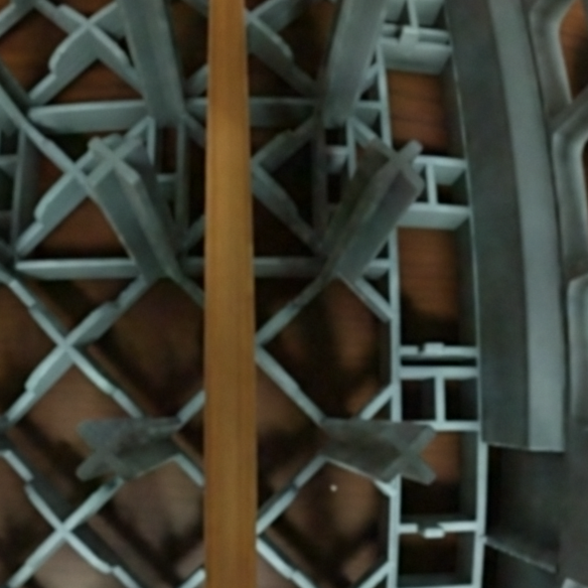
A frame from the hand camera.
[request] Determine whether the grey dishwasher rack seen at (534, 279) is positioned at a distance of less than 4 inches from the camera. Yes or no?
[reply] No
[request] Between point (523, 177) and point (167, 97), what's closest to the camera?
[reply] point (523, 177)
[request] Is the distance from the camera to point (88, 549) greater than the distance to point (327, 400)? Yes or no?
[reply] No
